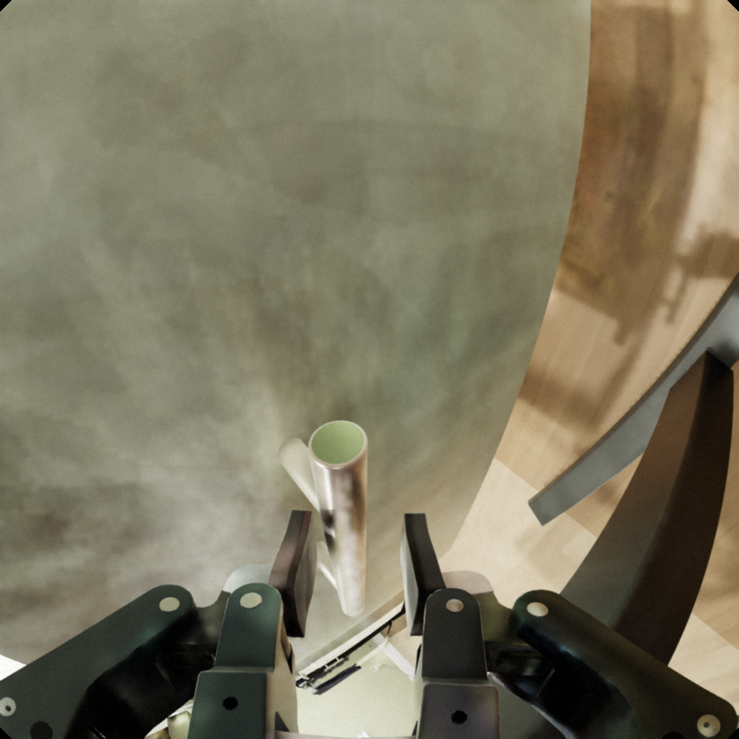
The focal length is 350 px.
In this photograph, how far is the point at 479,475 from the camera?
27.6 centimetres

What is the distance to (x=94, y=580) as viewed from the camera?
0.242ft

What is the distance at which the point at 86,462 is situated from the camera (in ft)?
0.20

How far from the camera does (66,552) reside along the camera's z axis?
0.06 m

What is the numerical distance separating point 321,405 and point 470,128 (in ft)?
0.31

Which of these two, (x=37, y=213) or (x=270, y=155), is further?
(x=270, y=155)

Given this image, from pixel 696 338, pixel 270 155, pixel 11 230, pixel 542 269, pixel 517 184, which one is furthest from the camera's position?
pixel 696 338

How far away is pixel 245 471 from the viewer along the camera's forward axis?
96 mm

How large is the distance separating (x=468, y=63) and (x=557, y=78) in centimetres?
6.3

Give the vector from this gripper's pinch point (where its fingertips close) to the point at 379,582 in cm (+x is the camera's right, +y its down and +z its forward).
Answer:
(1.2, 12.6, 15.5)

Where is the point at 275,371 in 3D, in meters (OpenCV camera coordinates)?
(-0.023, 0.000, 0.086)

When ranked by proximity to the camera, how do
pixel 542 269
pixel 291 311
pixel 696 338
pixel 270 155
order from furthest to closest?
1. pixel 696 338
2. pixel 542 269
3. pixel 291 311
4. pixel 270 155

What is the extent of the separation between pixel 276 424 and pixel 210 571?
0.07m

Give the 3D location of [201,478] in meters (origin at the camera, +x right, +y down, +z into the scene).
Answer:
(-0.046, 0.030, 0.086)

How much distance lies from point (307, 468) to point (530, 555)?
1038 mm

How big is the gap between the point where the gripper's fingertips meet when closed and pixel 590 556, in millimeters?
209

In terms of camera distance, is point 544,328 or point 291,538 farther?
point 544,328

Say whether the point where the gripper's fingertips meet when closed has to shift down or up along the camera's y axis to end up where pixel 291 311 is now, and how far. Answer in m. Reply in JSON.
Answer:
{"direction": "up", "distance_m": 0.068}

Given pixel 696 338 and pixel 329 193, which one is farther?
pixel 696 338

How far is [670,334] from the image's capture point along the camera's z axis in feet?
1.34

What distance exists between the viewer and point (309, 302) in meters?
0.08

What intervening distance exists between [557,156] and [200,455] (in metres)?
0.17

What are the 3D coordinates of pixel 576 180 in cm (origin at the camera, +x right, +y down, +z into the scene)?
(32.8, -29.8, 43.8)

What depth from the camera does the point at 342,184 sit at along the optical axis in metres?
0.07

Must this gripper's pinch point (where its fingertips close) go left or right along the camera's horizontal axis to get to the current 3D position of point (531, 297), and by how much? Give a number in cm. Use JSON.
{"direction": "right", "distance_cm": 8.7}

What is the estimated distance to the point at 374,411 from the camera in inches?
4.89

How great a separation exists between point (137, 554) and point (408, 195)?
0.13m
